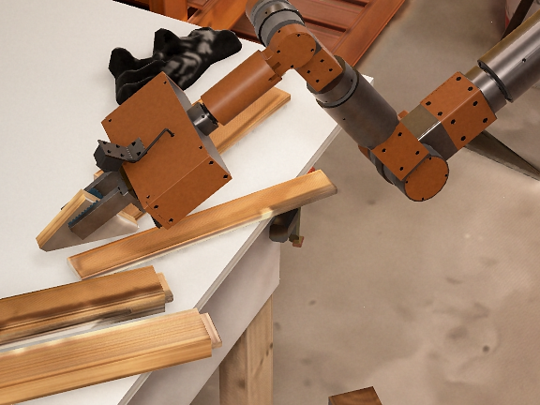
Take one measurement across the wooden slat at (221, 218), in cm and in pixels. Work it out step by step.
Real size ~ 32.0 cm
Edges: (72, 271), (331, 181)
Size in pixels = sqrt((331 - 72)**2 + (271 - 181)**2) = 274 px
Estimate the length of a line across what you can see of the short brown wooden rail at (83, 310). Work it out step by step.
Real size ~ 5.2 cm
Edges: (77, 282), (88, 328)
Size in pixels = sqrt((88 - 77)**2 + (328 - 282)**2) = 47 px
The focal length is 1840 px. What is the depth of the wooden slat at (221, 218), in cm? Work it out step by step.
Distance from the camera = focal length * real size / size in pixels = 1840 * 32.0 / 274 = 214.9 cm
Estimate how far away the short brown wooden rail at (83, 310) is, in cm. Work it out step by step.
Distance from the camera = focal length * real size / size in pixels = 1840 * 5.2 / 47 = 203.6 cm
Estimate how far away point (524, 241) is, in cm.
339.9
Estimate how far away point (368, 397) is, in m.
1.70
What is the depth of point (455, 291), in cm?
328.8
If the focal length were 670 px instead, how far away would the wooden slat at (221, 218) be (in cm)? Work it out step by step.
Distance from the camera = focal length * real size / size in pixels = 670 * 32.0 / 274 = 78.2 cm
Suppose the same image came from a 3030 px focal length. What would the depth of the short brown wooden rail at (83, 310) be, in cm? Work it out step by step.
Distance from the camera = focal length * real size / size in pixels = 3030 * 5.2 / 47 = 335.2 cm
